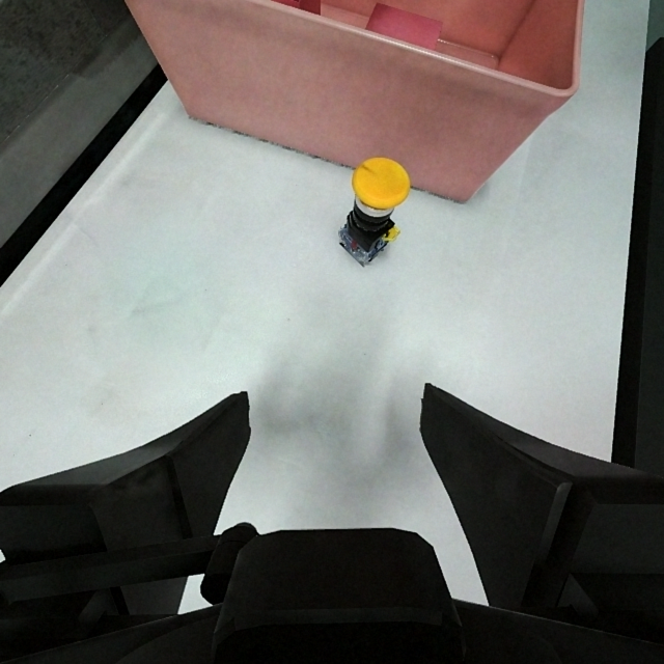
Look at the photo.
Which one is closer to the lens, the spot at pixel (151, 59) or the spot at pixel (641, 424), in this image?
spot at pixel (641, 424)
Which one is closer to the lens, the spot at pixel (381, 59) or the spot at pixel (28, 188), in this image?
spot at pixel (381, 59)
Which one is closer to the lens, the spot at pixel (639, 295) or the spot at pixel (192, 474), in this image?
spot at pixel (192, 474)
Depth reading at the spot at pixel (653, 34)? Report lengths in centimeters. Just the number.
51.2
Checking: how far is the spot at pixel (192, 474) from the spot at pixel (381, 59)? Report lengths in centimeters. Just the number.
24.2
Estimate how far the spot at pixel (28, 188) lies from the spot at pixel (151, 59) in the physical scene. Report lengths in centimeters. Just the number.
17.8
